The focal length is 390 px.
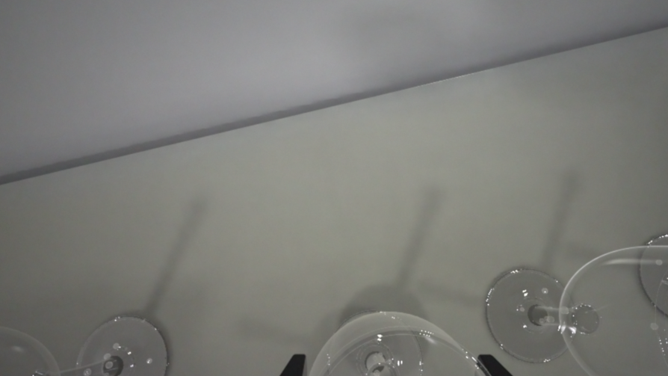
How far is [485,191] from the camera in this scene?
0.259m

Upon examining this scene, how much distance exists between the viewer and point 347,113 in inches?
10.96

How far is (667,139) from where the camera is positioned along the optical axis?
0.263 m

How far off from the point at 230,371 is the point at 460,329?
14.2 cm

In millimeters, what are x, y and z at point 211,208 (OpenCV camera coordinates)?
(-82, 14, 263)

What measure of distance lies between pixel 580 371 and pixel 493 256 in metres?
0.081

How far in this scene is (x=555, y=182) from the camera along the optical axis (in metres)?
0.258

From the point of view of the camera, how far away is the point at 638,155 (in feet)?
0.857

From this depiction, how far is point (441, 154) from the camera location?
0.267 meters

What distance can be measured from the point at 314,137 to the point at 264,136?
3.5 centimetres

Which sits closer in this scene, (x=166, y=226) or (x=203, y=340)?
(x=203, y=340)

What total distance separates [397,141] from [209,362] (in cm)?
18.5

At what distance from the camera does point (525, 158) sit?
0.264m

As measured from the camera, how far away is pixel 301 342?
0.780 feet

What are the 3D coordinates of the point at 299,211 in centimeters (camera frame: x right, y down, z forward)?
(-2.3, 1.6, 26.0)

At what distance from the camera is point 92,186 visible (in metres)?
0.271

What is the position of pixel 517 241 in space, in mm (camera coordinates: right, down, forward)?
(119, 35, 249)

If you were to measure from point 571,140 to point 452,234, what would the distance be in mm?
109

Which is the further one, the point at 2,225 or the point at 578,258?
the point at 2,225

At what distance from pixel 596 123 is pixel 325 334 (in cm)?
23.4
